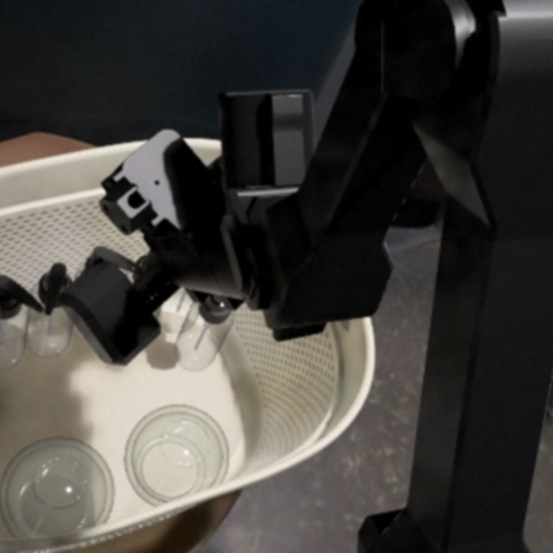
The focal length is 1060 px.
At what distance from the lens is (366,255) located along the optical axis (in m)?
0.542

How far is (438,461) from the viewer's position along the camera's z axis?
42.1 cm

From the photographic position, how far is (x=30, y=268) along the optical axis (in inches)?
35.85

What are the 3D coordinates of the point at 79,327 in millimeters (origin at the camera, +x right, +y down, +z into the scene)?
(-128, 33, 695)

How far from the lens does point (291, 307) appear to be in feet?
1.828

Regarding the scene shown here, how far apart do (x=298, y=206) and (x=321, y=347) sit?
0.335 metres

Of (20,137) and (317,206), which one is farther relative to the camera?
(20,137)

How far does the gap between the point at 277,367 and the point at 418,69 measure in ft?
1.986

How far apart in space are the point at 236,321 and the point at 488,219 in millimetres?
642

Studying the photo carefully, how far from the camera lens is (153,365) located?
0.983 metres

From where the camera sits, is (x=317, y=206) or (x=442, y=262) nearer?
(x=442, y=262)

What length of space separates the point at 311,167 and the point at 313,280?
0.060 metres

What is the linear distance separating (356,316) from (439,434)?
0.173m

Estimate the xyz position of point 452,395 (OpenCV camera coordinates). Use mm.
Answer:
(67, 45, 403)

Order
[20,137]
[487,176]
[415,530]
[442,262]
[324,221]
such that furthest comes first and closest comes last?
[20,137], [324,221], [415,530], [442,262], [487,176]

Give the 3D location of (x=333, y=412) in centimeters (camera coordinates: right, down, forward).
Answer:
(4.4, 10.4, 81.7)

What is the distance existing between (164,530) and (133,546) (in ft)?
0.099

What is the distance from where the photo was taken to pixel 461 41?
12.93 inches

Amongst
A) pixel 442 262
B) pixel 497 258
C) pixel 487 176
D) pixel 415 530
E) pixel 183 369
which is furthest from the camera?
pixel 183 369

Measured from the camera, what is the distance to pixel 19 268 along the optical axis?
0.903m

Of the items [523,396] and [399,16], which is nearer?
[399,16]

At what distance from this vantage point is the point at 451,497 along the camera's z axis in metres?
0.415

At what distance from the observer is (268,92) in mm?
628
